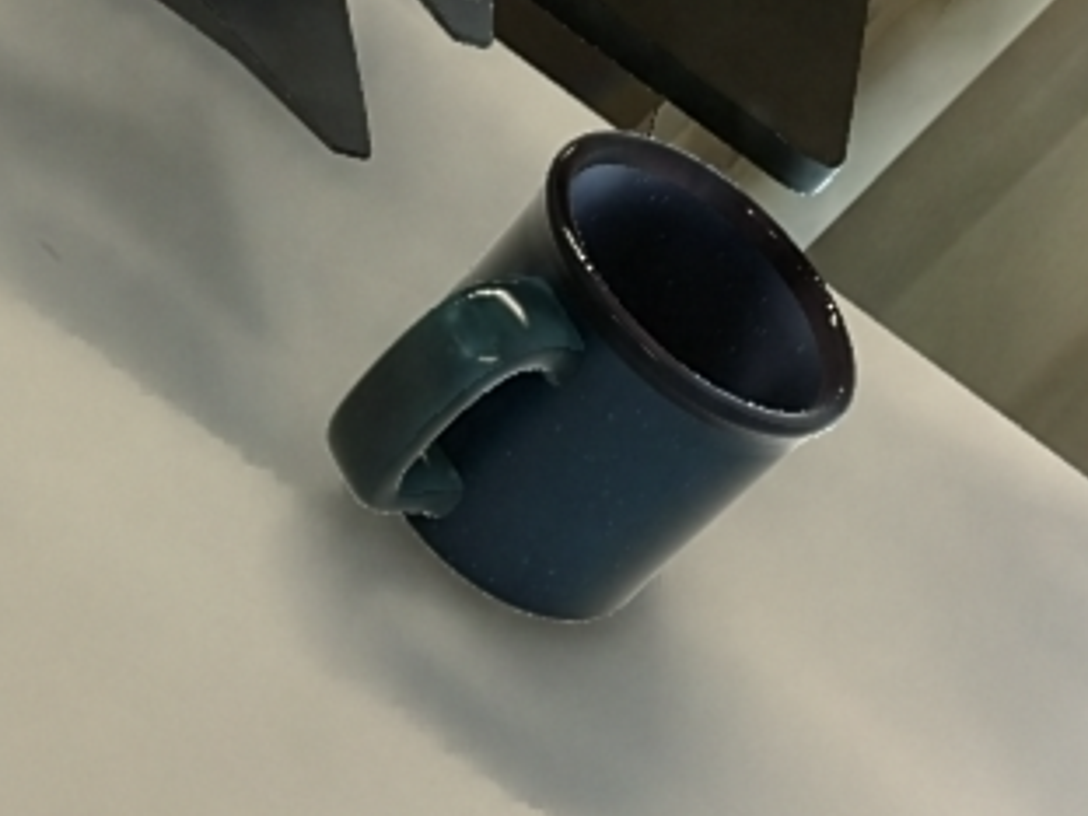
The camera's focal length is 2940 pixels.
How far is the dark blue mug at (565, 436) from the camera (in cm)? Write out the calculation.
Real size ~ 13.3 cm
Opposite edges: (451, 567), (765, 210)
Apparent size = sqrt((765 - 451)**2 + (567 - 210)**2) = 475 px
Distance from the camera = focal length * real size / apparent size = 2940 * 13.3 / 475 = 82.3 cm
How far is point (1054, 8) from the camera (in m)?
2.244
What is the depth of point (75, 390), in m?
0.731
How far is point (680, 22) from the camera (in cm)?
106.5
